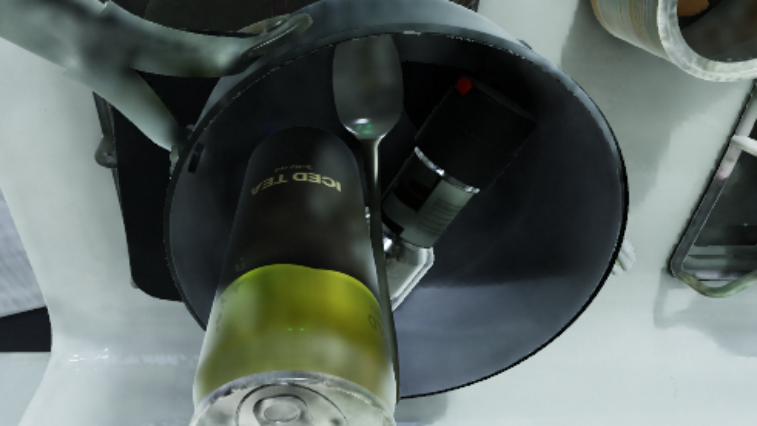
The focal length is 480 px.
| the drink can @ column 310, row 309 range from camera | 12.3 cm. |
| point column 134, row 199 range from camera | 25.8 cm. |
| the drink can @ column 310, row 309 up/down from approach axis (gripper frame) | 2.1 cm up. |
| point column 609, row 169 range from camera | 15.8 cm. |
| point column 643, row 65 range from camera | 27.6 cm. |
